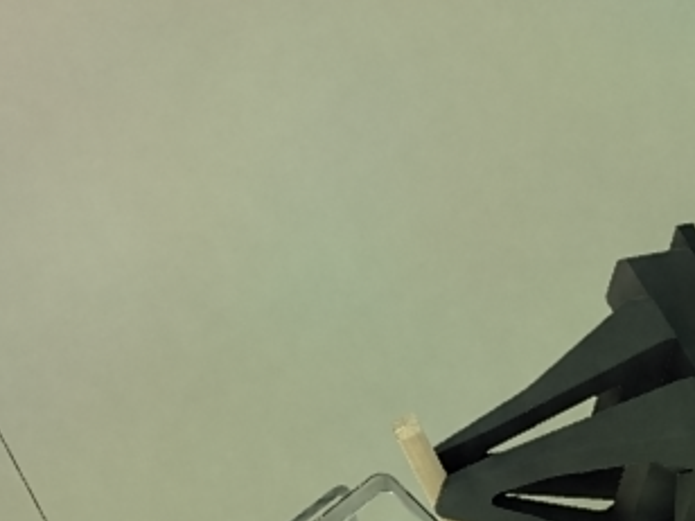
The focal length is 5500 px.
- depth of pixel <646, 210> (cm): 202
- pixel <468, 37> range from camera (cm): 207
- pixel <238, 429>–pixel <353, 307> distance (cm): 6
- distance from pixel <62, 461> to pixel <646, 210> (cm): 23
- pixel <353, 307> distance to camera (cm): 201
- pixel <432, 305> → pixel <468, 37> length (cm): 12
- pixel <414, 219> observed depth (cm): 203
